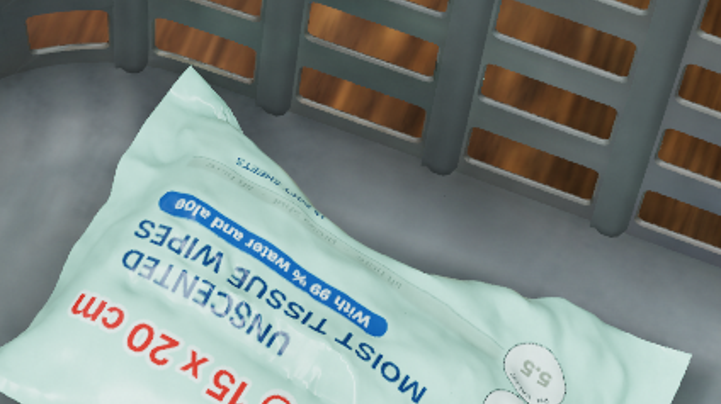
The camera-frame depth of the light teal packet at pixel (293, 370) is 61.5 centimetres.
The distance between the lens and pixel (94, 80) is 67.0 centimetres.
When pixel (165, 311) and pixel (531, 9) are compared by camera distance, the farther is pixel (531, 9).
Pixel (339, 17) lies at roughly 72.1 centimetres from the camera.
